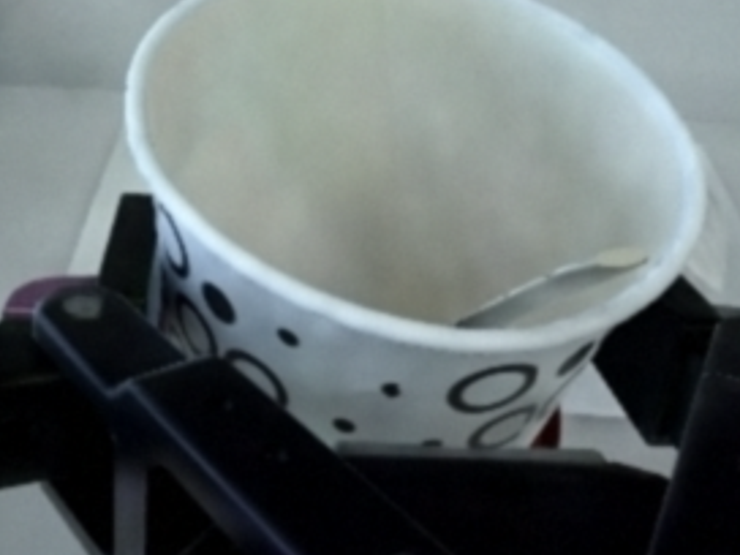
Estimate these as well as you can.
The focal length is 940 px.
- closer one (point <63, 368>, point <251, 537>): Point <251, 537>
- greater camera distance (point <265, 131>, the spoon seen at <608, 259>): Point <265, 131>
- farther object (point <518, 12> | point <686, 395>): Point <518, 12>
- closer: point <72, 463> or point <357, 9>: Point <72, 463>
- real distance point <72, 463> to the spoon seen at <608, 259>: 6.9 centimeters
